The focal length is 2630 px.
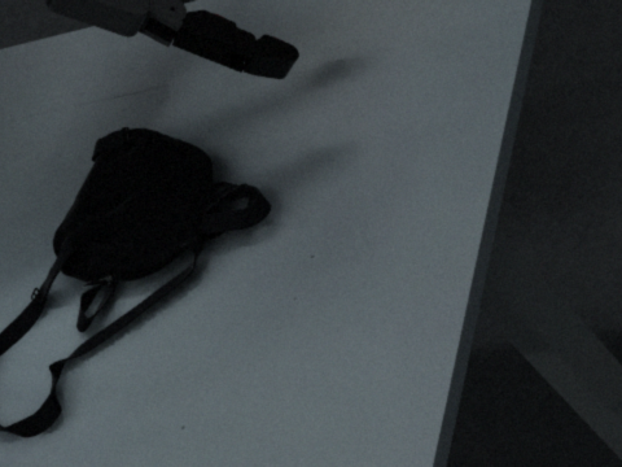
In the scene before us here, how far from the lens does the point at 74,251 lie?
325.9 cm

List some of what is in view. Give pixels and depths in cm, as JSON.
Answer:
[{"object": "black backpack", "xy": [138, 222], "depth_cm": 322.7}]

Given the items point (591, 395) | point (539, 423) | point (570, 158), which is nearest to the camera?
point (591, 395)

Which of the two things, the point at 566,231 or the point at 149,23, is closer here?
the point at 149,23

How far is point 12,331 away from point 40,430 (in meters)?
0.184

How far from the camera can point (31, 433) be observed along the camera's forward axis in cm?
319.2

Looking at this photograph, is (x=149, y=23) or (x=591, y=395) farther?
(x=591, y=395)

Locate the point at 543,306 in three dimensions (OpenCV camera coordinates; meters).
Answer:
(0.285, 0.090, 3.227)

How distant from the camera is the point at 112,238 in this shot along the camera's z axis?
3.243 metres

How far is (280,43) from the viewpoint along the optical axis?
3.095 meters

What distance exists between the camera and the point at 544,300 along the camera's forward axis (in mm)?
3232

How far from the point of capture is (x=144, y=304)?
3200mm

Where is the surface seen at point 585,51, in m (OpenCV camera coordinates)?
(0.435, -0.289, 4.177)

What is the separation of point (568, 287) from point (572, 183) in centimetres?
19.6

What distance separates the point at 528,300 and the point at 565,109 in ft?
3.206

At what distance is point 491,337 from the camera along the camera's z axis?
393.7cm

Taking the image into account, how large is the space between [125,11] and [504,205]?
119.2cm

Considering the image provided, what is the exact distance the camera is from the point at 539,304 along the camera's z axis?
3.220m
